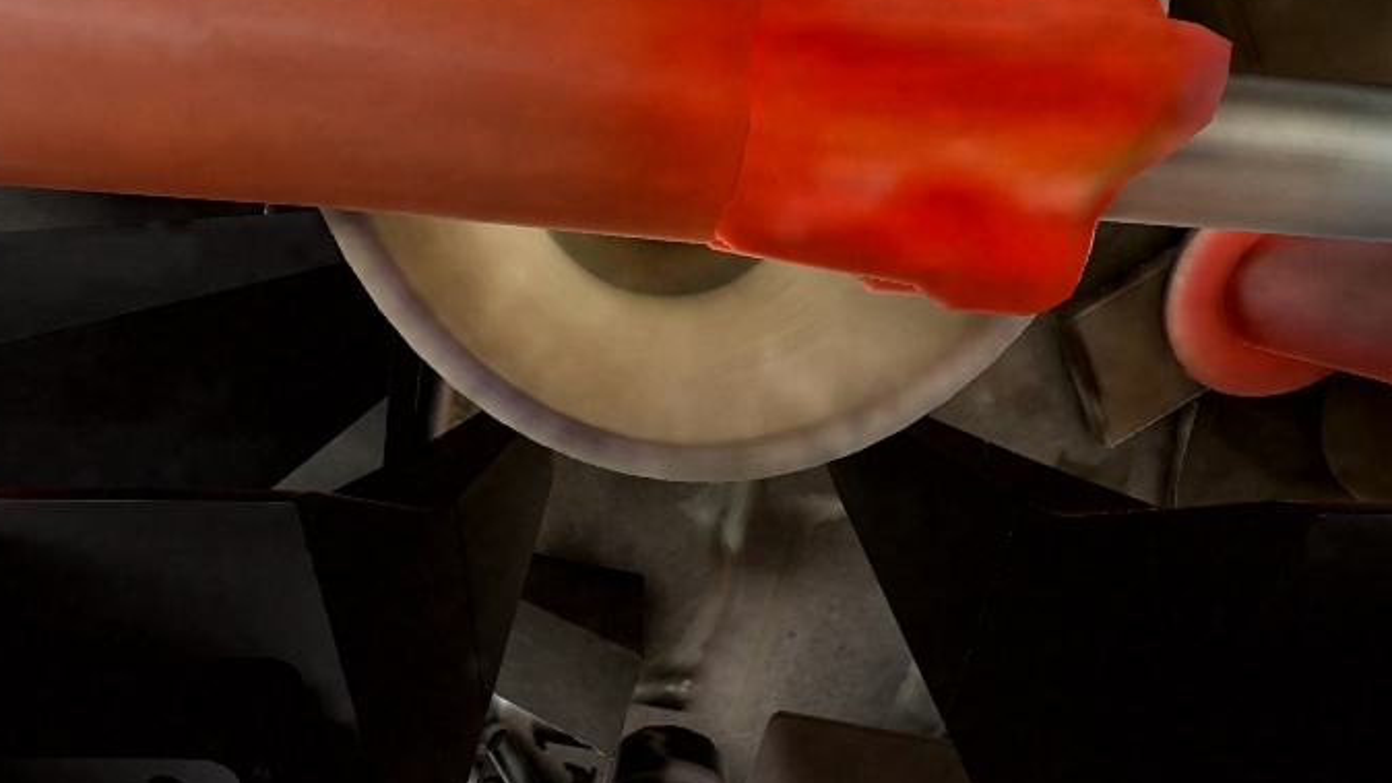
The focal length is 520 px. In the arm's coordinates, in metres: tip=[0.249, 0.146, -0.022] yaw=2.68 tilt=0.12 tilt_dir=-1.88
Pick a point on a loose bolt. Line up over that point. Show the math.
Loose bolt: pixel (500, 744)
Spot straight below the gripper: (678, 357)
Gap right in the picture ~ -0.054 m
Gap up in the picture ~ -0.130 m
Picture right, in the arm's axes = (cos(yaw), sin(yaw)) = (cos(2.68), sin(2.68)) = (-0.895, 0.445)
Picture up, in the arm's axes = (-sin(yaw), cos(yaw)) = (-0.445, -0.895)
Move = gap right * picture right + gap up * picture up = -0.054 * (-0.895, 0.445) + (-0.130) * (-0.445, -0.895) = (0.106, 0.092) m
New position = tip + move = (0.249, 0.146) + (0.106, 0.092) = (0.355, 0.238) m
Distance to move = sqrt(0.106**2 + 0.092**2) = 0.140 m
Lined up before moving (within 0.02 m)? 0.140 >= 0.02, so no
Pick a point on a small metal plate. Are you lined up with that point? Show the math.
Small metal plate: pixel (1141, 374)
Spot straight below the gripper: (678, 357)
Gap right in the picture ~ 0.117 m
Gap up in the picture ~ -0.001 m
Picture right, in the arm's axes = (cos(yaw), sin(yaw)) = (cos(2.68), sin(2.68)) = (-0.895, 0.445)
Picture up, in the arm's axes = (-sin(yaw), cos(yaw)) = (-0.445, -0.895)
Move = gap right * picture right + gap up * picture up = 0.117 * (-0.895, 0.445) + (-0.001) * (-0.445, -0.895) = (-0.104, 0.053) m
New position = tip + move = (0.249, 0.146) + (-0.104, 0.053) = (0.145, 0.199) m
Distance to move = sqrt((-0.104)**2 + 0.053**2) = 0.117 m
Lined up (within 0.02 m)? 0.117 >= 0.02, so no
